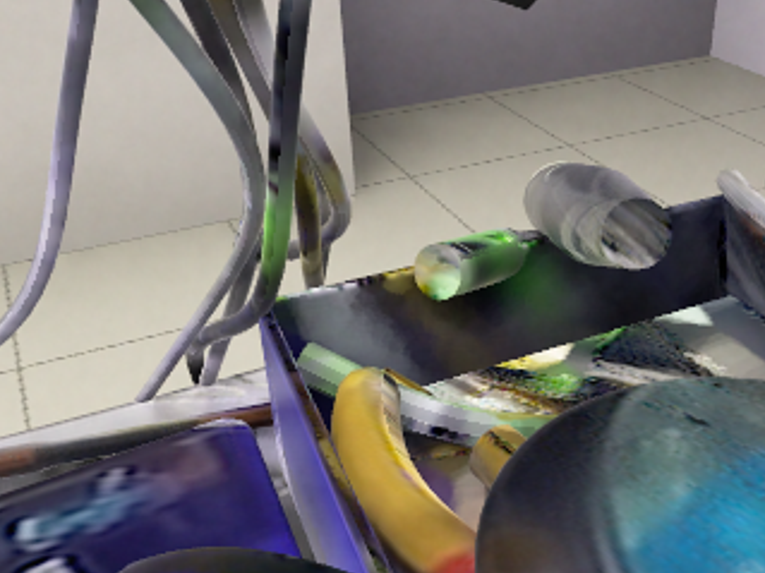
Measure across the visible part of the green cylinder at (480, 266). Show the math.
Real size ≈ 1.1 cm
Edge pixels: (473, 235), (485, 285)
Apparent size = √((485 - 473)² + (285 - 235)²) = 51 px
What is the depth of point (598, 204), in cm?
15.9
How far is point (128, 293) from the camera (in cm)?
180.2
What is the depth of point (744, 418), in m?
0.116
